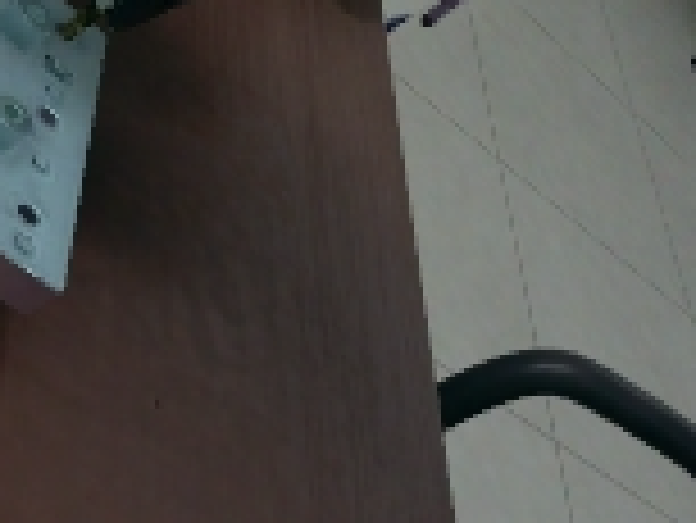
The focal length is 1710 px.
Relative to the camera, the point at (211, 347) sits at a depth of 0.55 m.
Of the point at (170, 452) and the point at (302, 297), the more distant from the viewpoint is the point at (302, 297).
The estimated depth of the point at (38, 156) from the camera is 0.46 m.
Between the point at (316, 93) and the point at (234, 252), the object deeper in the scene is the point at (316, 93).
